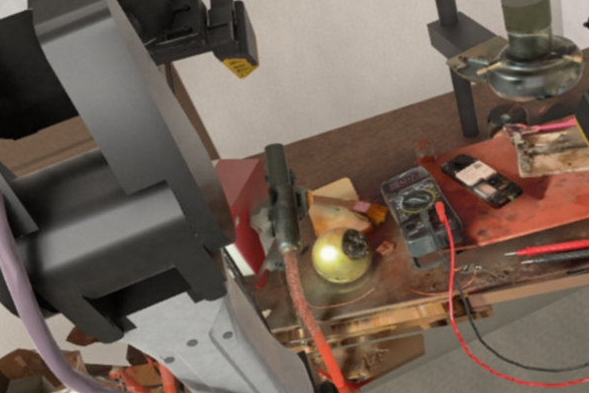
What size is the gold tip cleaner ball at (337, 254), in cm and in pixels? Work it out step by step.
True span ≈ 7.1 cm
Opposite edges: (311, 254), (371, 254)
Apparent span = 371 − 311 = 60 px
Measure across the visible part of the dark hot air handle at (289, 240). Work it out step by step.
True span ≈ 22.7 cm
Opposite edges: (272, 144), (307, 333)
Apparent span = √((307 − 272)² + (333 − 144)²) = 192 px
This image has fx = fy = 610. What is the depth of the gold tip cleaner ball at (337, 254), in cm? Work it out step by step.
Depth = focal length × true span / apparent span = 610 × 7.1 / 60 = 72.2 cm
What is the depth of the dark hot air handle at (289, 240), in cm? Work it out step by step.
Depth = focal length × true span / apparent span = 610 × 22.7 / 192 = 72.1 cm
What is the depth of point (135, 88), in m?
0.223
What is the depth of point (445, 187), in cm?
80.3
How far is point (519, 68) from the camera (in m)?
0.640
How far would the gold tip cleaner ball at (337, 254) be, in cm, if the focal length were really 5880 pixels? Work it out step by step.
Depth = focal length × true span / apparent span = 5880 × 7.1 / 60 = 695.8 cm
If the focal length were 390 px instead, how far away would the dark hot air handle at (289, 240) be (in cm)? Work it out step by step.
Depth = focal length × true span / apparent span = 390 × 22.7 / 192 = 46.1 cm
